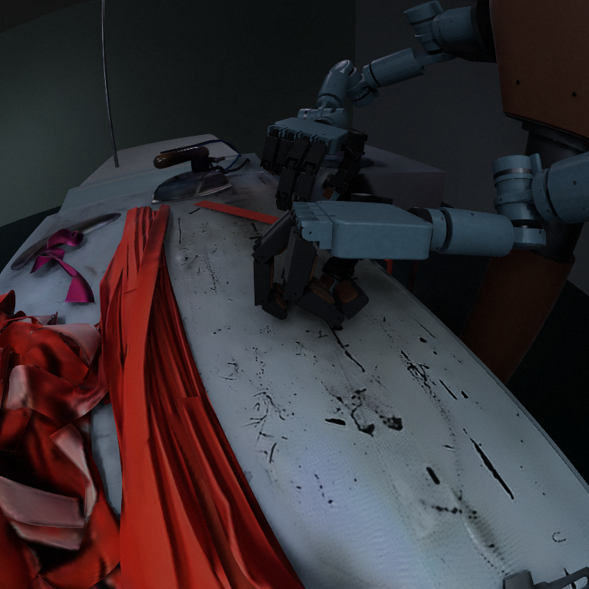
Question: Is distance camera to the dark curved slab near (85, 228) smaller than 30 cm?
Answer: No

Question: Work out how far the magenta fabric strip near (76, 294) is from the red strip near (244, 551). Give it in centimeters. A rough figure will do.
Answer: 38

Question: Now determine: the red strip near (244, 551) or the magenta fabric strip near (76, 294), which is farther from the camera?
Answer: magenta fabric strip

